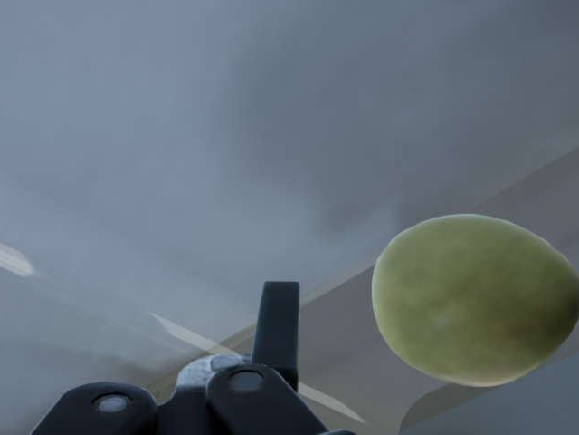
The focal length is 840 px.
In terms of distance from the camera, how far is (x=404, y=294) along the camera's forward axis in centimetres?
15.8

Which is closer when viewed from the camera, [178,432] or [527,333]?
[178,432]

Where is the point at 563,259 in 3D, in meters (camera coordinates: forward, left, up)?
(0.165, -0.054, -0.008)

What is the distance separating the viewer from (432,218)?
0.169 meters

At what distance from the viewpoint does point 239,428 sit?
0.361ft

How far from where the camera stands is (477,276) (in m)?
0.154

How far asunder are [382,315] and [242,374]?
0.050 metres

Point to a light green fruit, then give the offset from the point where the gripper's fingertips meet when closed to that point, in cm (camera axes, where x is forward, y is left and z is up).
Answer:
(497, 286), offset (-1.7, -0.7, 0.8)

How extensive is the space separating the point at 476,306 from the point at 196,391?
56 mm

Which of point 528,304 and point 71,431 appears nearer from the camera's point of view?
point 71,431

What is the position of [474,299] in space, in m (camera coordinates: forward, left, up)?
(0.153, -0.034, -0.015)

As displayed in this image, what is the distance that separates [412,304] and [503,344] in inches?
0.74

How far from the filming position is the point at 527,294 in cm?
15.6

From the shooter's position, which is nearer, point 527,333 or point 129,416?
point 129,416

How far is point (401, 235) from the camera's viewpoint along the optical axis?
167 mm

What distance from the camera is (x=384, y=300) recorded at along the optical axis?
164 mm

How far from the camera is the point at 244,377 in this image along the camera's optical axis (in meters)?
0.123
